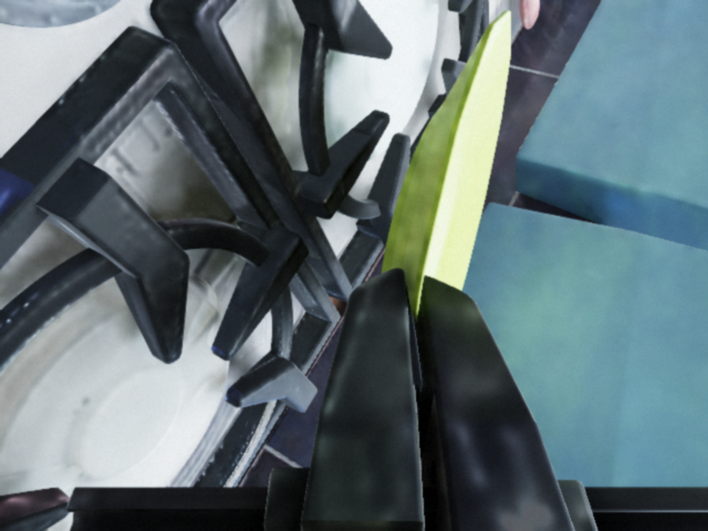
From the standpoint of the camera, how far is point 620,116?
25.9 centimetres

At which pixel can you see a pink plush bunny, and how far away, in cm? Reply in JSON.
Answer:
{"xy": [530, 7], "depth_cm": 30.6}

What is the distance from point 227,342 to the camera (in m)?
0.145

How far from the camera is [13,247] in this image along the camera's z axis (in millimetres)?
94

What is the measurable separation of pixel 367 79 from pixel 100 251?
0.355 feet

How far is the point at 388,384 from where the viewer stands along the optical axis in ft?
0.268

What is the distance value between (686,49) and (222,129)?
247 millimetres

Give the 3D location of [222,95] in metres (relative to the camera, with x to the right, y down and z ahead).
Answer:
(-0.030, -0.039, 0.127)

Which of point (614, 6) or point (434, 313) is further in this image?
point (614, 6)

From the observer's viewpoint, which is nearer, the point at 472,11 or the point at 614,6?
the point at 472,11

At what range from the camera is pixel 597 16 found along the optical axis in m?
0.298

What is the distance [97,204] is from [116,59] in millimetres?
31

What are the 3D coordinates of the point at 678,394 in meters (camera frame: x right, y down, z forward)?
(0.112, 0.044, 0.190)

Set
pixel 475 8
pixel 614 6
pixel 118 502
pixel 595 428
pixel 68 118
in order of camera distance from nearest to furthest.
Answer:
pixel 118 502 < pixel 68 118 < pixel 595 428 < pixel 475 8 < pixel 614 6

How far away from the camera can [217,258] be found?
15.9cm

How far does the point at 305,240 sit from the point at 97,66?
89mm

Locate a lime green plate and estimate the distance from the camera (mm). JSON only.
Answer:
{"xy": [455, 153], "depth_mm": 141}

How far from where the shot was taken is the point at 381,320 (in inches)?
3.64

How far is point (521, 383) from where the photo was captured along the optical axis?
20.7 centimetres
